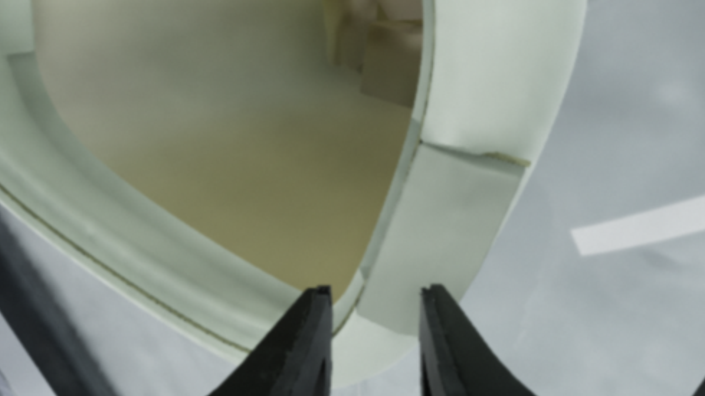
**Forward distance along the gripper's axis, fingertips to pixel 392,117? [centimeters] Answer in a sentence.**
Ignoring sideways offset, pixel 392,117 is ahead of the fingertips along the approach axis by 36.2cm.

**Need to know: does aligning with pixel 312,98 require a leftward move of the jaws?**
Yes.

**Estimate how much forward motion is left before the fingertips draw even with pixel 392,137. [centimeters] Answer in a sentence.**
To be level with pixel 392,137, the gripper must still advance 31.7cm.

**What's the distance from my viewpoint to pixel 312,98? [centimeters] Answer in a sentence.**
Seen from the camera, pixel 312,98 lies at a depth of 44.1cm.

**how far is pixel 392,137 off the gripper centerline, left or right? [centimeters] Answer in a sentence.**
The left-right offset of pixel 392,137 with respect to the end effector is 0.6cm right.

